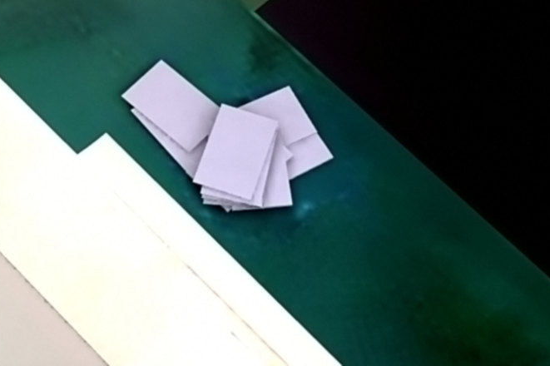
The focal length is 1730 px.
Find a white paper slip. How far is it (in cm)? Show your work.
Position in the image: (230, 165)
Edges: (208, 141), (264, 161)
Span in the image = √((264 - 208)² + (161 - 141)²) = 59 px
Actual span ≈ 5.3 cm
Distance from the camera = focal length · actual span / span in the image = 1730 · 5.3 / 59 = 155.4 cm
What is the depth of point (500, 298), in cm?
150.3
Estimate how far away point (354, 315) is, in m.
1.485
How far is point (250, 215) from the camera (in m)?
1.528
